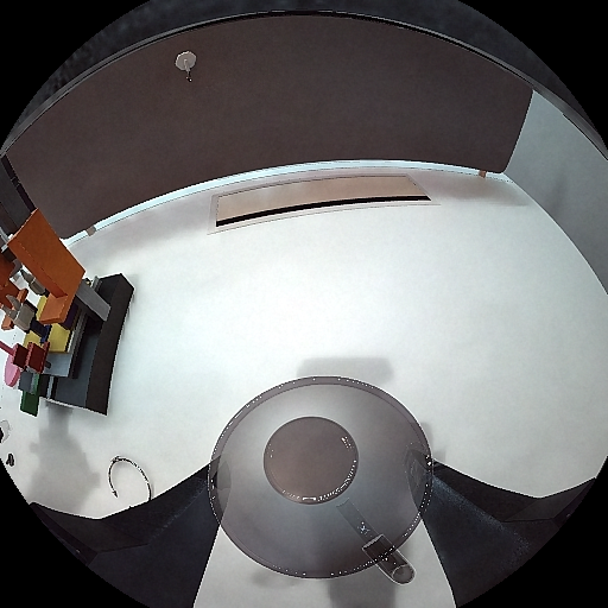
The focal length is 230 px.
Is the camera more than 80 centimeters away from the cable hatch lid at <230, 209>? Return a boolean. False
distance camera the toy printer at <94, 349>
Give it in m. 0.172 meters
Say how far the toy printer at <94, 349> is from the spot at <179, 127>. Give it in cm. 34.3 centimeters
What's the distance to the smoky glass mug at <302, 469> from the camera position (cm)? 12.6 centimeters
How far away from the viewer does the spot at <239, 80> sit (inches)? 9.0 inches
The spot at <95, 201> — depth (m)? 0.299 meters
